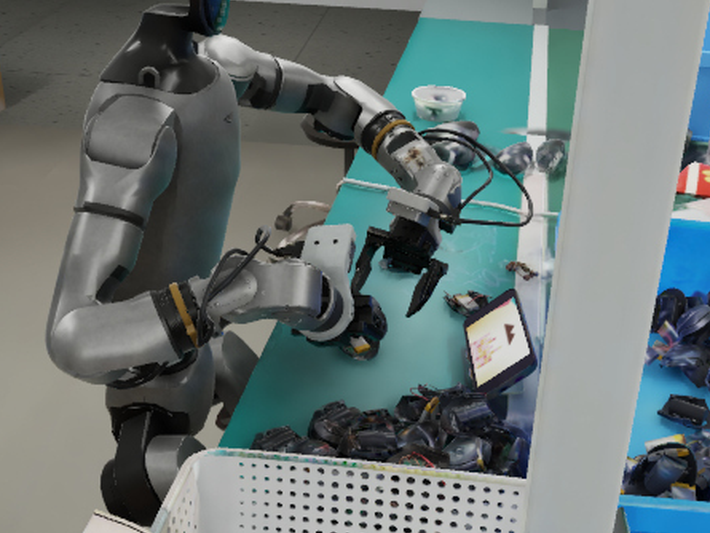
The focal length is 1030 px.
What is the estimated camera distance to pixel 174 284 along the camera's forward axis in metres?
0.932

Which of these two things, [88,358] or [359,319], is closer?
[88,358]

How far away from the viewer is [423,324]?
1333mm

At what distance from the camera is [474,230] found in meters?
1.587

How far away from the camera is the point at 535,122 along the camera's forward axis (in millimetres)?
2030

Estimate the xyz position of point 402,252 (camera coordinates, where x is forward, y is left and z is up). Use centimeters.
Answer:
(120.4, -5.6, 1.6)

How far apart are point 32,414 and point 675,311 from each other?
1.598 m

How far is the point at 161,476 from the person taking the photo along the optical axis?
1143mm

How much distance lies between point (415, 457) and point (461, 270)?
493 millimetres

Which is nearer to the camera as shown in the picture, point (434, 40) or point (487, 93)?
point (487, 93)

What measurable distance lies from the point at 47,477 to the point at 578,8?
6.145ft

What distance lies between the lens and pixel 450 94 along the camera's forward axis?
2.071m

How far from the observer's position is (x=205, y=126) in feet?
3.430

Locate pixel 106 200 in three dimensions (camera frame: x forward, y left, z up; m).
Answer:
(0.932, 0.224, 0.059)

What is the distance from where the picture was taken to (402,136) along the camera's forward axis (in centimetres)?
128.2

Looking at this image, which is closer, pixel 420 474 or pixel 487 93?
pixel 420 474

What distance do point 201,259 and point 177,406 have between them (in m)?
0.198
